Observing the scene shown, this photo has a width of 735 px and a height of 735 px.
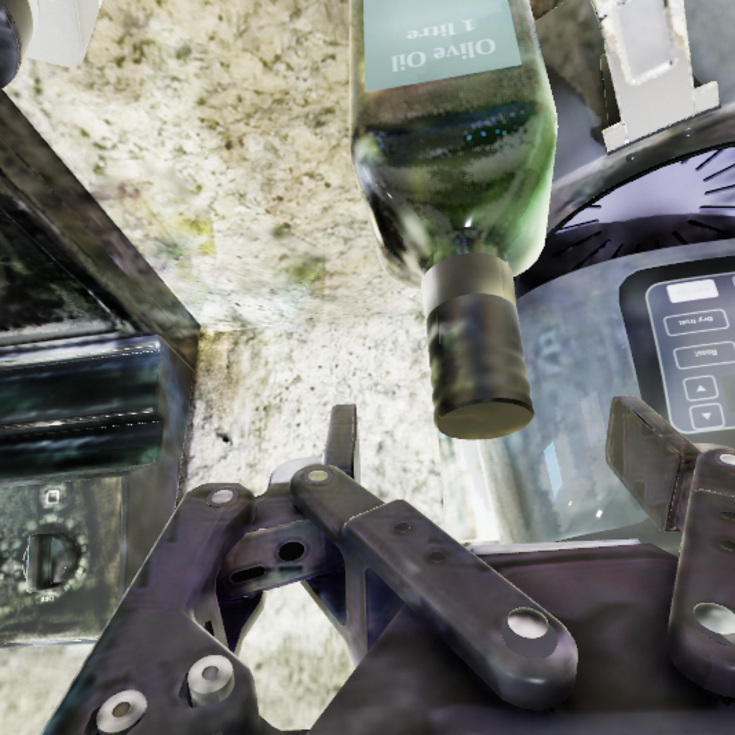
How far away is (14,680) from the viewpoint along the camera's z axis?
533 mm

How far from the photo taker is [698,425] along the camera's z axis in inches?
10.41

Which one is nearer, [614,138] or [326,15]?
[614,138]

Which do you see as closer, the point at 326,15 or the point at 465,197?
the point at 465,197

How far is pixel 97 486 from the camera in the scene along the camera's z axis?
1.641 ft

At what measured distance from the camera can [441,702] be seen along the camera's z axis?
6.7 cm

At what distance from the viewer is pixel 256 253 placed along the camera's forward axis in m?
0.563

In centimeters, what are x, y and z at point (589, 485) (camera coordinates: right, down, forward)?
(11.5, 6.1, 28.4)

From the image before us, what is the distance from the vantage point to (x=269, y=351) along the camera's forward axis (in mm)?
657

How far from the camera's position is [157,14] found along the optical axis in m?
0.367

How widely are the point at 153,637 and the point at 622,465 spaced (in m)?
0.124

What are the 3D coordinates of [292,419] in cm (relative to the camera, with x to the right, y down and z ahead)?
(-8.0, 5.6, 60.9)

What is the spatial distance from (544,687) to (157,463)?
1.760 ft

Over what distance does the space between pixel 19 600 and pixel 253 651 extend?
203 millimetres

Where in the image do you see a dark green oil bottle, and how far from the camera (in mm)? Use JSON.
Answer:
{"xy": [450, 167], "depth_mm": 183}

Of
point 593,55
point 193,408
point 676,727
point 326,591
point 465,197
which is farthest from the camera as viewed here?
point 193,408

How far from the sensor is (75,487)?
504mm

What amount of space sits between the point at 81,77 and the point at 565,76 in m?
0.321
